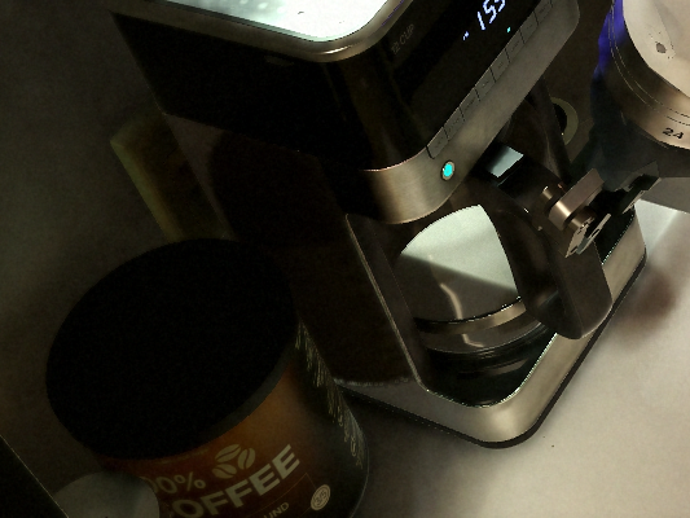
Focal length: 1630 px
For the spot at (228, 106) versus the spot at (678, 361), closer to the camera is the spot at (228, 106).
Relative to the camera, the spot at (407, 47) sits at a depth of 34 in.
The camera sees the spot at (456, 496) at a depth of 42 in.
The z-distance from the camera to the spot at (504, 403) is 41 in.
